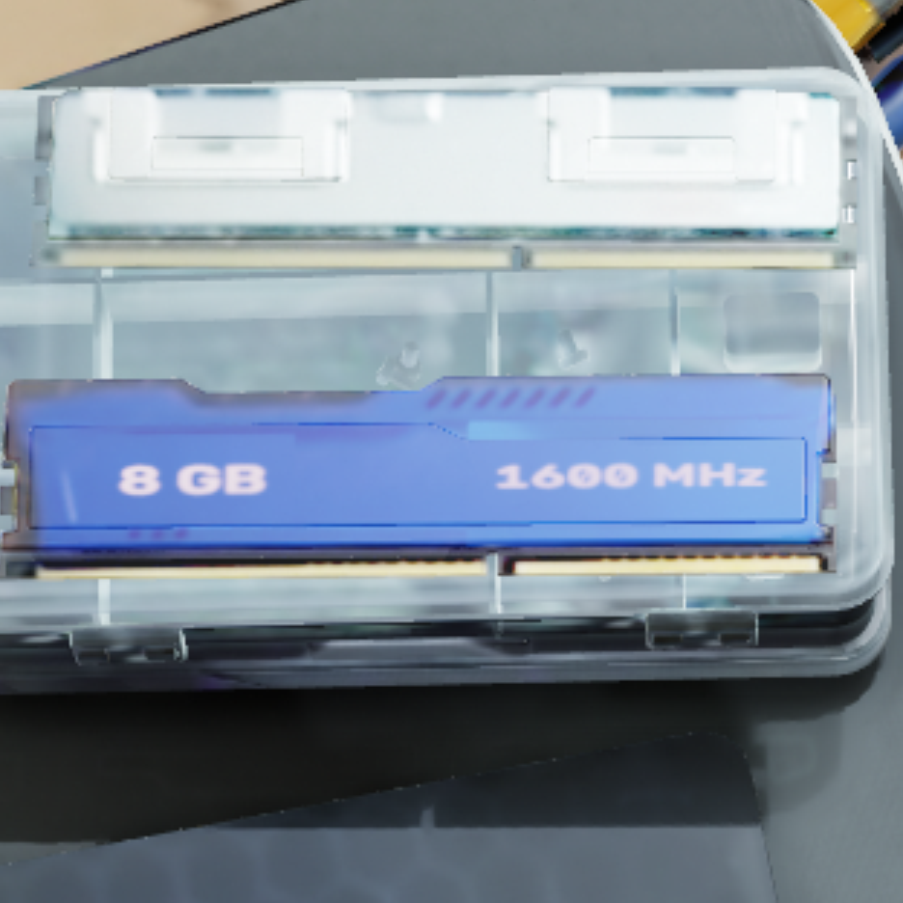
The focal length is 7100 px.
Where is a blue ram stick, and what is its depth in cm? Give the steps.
Position in the image: (487, 487)
Edge pixels: (15, 479), (821, 473)
Size in the image = √((821 - 15)² + (479 - 473)²) = 806 px
Actual size ≈ 12.8 cm
Depth = focal length · actual size / size in the image = 7100 · 12.8 / 806 = 112.8 cm
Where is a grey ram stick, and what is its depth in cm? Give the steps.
Position in the image: (325, 206)
Edge pixels: (35, 177), (856, 177)
Size in the image = 856 - 35 = 821 px
Actual size ≈ 13.3 cm
Depth = focal length · actual size / size in the image = 7100 · 13.3 / 821 = 115.0 cm
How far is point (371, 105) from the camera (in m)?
1.152
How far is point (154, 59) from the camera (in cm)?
121.8
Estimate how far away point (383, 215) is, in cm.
114.6
